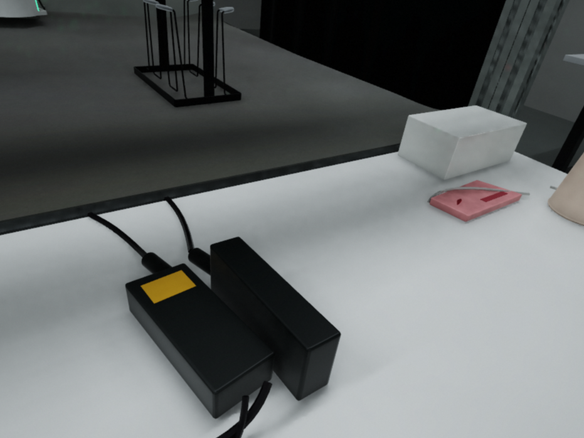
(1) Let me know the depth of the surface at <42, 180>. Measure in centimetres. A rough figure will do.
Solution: The camera is separated from the surface at <42, 180> by 43 centimetres.
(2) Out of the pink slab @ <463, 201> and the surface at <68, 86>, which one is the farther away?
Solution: Of the pink slab @ <463, 201> and the surface at <68, 86>, the one with the larger depth is the surface at <68, 86>.
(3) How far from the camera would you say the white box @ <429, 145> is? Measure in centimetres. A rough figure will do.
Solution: From where the picture was taken, the white box @ <429, 145> is about 56 centimetres away.
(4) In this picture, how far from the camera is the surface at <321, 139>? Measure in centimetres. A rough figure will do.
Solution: By my estimate, the surface at <321, 139> is 61 centimetres from the camera.
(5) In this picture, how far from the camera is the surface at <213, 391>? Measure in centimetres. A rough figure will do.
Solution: The picture puts the surface at <213, 391> at a depth of 22 centimetres.
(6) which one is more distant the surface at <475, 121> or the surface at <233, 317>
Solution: Of the two, the surface at <475, 121> and the surface at <233, 317>, the farther is the surface at <475, 121>.
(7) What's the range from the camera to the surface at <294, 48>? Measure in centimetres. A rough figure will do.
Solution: By my estimate, the surface at <294, 48> is 127 centimetres from the camera.
